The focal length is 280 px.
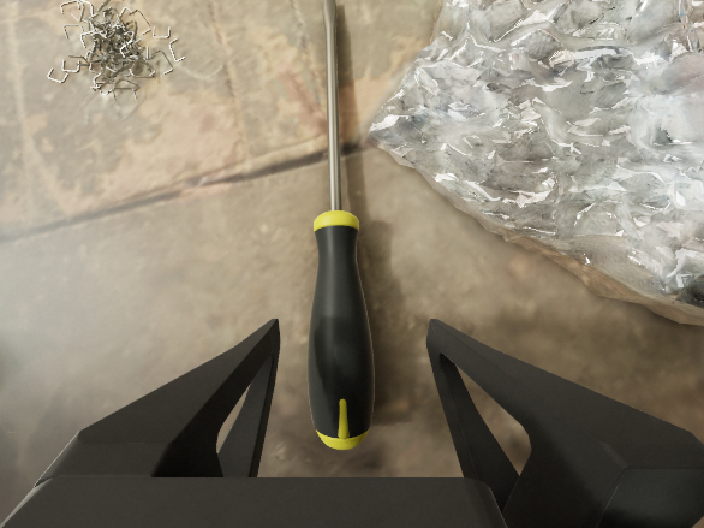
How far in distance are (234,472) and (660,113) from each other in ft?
0.817

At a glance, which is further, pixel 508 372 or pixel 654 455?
pixel 508 372

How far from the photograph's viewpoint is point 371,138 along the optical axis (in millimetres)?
172

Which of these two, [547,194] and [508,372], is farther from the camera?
[547,194]

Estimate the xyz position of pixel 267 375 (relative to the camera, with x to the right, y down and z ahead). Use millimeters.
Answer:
(-34, 42, 106)

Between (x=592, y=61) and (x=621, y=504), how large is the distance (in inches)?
7.57

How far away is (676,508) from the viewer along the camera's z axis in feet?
0.179

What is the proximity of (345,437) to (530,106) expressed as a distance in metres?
0.188

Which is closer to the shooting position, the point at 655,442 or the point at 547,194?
the point at 655,442

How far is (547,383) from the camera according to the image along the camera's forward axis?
7.1cm

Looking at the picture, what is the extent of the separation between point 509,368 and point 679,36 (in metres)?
0.193

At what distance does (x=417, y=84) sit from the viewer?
155mm

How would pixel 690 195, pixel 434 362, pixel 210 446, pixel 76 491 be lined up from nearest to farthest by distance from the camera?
pixel 76 491, pixel 210 446, pixel 434 362, pixel 690 195

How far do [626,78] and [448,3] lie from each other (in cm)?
10.1

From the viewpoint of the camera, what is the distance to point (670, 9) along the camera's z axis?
0.482 feet

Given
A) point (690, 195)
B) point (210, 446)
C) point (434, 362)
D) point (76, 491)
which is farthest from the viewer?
point (690, 195)

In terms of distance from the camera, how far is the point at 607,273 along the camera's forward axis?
0.161m

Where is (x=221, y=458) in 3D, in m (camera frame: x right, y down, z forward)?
(-0.042, 0.061, 0.088)

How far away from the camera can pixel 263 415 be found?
3.89 inches

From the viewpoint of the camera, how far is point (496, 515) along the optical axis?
0.042 metres

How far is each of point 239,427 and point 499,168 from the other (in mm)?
169

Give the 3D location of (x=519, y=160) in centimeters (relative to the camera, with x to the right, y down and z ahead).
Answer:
(9.0, -5.8, 16.1)

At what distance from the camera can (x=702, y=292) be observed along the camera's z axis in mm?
156
